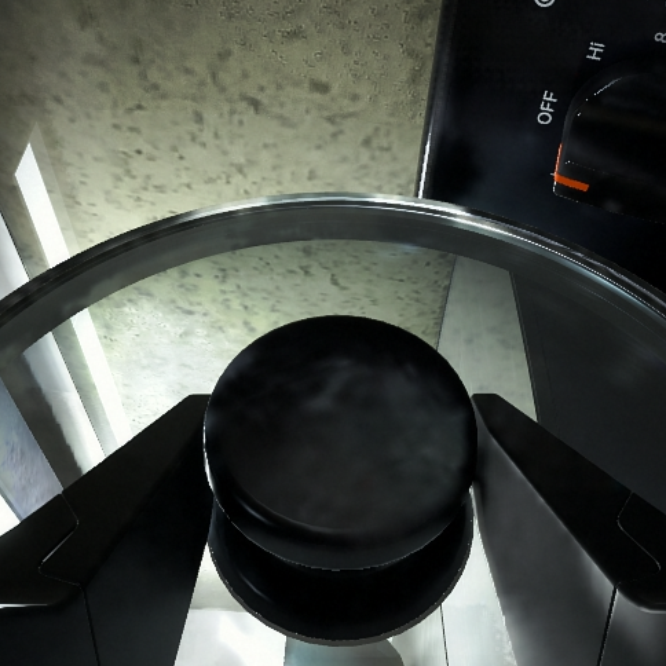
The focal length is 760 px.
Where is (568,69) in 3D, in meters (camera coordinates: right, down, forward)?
(0.075, -0.084, 0.243)

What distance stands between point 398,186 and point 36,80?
0.20m

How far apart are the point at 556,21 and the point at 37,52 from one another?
270 mm

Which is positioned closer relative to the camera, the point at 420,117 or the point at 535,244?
the point at 535,244

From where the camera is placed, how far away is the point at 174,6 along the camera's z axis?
363 mm

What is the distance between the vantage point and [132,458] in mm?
96

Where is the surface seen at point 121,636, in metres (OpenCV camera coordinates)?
(-0.022, 0.032, 0.081)

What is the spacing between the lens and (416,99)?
39.9 cm

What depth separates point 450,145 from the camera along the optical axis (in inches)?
10.97

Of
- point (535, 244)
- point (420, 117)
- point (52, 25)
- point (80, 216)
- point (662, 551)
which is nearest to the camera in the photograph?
point (662, 551)

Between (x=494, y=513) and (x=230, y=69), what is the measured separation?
0.33 metres

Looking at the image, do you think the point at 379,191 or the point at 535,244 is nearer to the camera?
the point at 535,244

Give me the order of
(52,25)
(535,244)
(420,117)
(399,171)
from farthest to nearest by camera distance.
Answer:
(399,171) → (420,117) → (52,25) → (535,244)

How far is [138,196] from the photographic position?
46.0 cm

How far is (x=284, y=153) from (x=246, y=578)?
345 mm

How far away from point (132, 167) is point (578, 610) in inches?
16.09

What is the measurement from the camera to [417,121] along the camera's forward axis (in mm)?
409

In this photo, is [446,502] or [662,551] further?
[446,502]

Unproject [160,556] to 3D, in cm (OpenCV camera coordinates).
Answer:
(-2.1, 2.7, 9.2)

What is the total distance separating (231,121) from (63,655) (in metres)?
0.38

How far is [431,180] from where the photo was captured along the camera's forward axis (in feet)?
0.96

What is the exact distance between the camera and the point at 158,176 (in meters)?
0.45

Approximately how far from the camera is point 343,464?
0.10 metres
